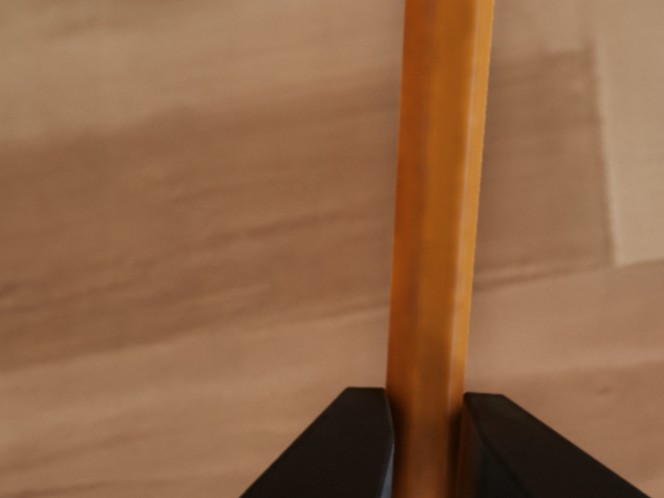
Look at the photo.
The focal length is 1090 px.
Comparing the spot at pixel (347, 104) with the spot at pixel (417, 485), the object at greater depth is the spot at pixel (347, 104).
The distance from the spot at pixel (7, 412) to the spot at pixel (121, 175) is 1.6 inches.
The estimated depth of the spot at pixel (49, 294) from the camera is 6.2 inches.
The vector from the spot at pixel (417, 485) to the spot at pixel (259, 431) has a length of 2.5 inches.
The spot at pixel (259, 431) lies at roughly 6.5 inches from the camera.
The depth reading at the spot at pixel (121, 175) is 5.9 inches.
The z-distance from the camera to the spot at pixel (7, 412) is 6.4 inches.
